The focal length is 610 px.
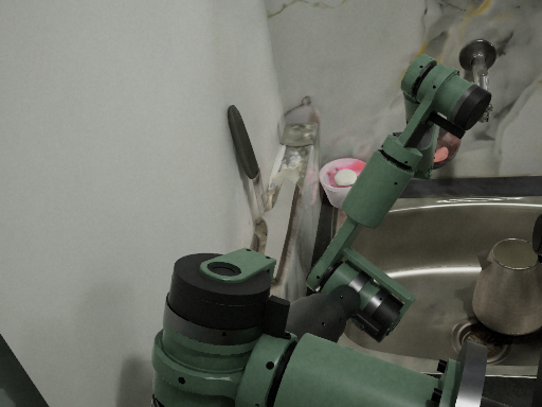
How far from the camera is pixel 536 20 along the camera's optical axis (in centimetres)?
115.9

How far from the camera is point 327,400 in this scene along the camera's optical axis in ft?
1.513

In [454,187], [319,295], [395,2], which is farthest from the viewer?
[454,187]

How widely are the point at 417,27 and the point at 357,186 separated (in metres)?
0.516

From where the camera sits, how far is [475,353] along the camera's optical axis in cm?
45.3

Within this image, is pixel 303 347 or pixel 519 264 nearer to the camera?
pixel 303 347

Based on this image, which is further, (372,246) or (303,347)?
(372,246)

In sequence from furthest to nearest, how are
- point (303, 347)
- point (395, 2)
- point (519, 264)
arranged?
point (519, 264) > point (395, 2) > point (303, 347)

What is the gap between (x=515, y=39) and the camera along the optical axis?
3.897 ft

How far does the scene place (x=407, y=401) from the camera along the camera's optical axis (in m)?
0.455

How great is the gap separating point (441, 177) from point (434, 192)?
0.180 feet

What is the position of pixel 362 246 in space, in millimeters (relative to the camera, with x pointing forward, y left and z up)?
(1394, -209, -98)

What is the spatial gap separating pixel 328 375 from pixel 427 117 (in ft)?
1.445

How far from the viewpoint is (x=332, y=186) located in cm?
137.5

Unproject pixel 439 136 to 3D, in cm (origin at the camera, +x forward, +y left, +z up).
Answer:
(116.8, -32.3, 12.8)

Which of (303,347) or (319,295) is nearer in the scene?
(303,347)

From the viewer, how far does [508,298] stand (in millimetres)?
1192

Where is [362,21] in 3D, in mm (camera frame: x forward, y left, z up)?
(1214, -182, 361)

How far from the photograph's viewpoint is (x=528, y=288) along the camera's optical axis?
3.862 feet

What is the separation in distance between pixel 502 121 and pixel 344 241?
0.634m

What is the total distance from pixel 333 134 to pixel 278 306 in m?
0.931

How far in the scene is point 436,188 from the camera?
1.391 m

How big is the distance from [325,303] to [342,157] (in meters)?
0.721
